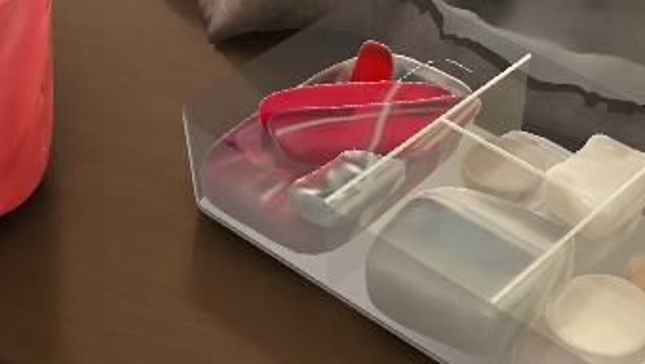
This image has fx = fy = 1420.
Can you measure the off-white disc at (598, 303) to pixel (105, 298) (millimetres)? My estimate is 133 millimeters.
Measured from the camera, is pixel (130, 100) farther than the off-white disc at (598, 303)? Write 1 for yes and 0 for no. 1
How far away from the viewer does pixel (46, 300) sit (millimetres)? Somewhere near 389 millimeters.
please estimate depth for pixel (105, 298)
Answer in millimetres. Looks like 389 millimeters.
